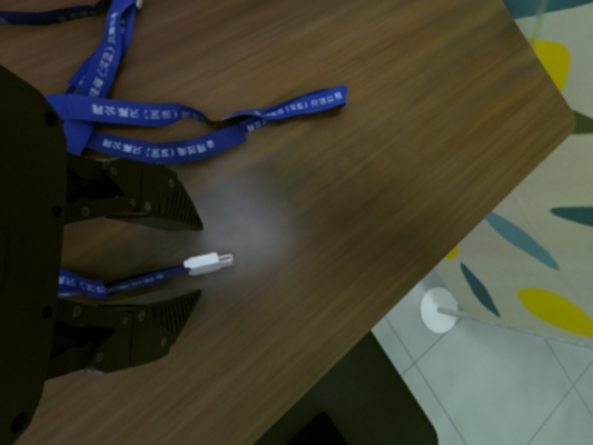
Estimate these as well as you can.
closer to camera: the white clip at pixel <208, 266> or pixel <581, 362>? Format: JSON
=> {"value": "white clip at pixel <208, 266>"}
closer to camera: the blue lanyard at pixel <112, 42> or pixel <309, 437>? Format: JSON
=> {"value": "blue lanyard at pixel <112, 42>"}
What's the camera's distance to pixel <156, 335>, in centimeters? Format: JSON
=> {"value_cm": 14.0}
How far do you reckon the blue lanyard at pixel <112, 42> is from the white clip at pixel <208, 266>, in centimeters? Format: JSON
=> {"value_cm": 22.1}
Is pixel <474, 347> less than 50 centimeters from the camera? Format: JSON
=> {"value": false}
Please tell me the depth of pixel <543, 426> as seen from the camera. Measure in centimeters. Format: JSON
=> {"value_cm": 124.9}
